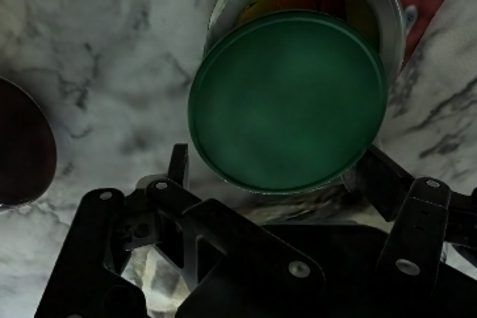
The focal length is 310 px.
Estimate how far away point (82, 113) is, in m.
0.212
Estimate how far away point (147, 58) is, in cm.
19.3
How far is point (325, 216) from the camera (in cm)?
21.1
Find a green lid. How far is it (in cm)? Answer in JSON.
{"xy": [327, 99], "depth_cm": 13.4}
